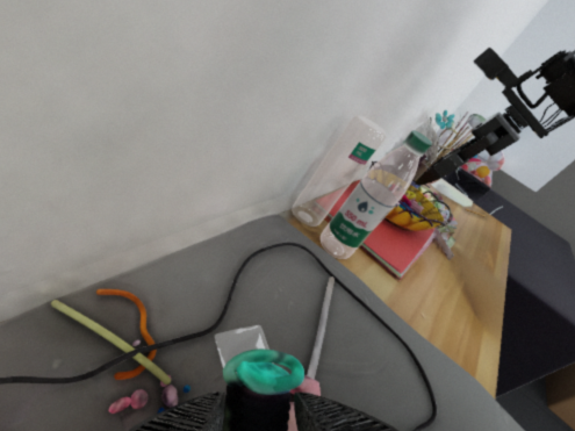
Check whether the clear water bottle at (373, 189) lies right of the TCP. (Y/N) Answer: Y.
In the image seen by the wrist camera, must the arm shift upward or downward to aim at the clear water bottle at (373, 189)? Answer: Up.
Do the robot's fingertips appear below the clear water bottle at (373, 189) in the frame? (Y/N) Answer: Y.
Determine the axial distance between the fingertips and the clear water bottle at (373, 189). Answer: About 316 mm.
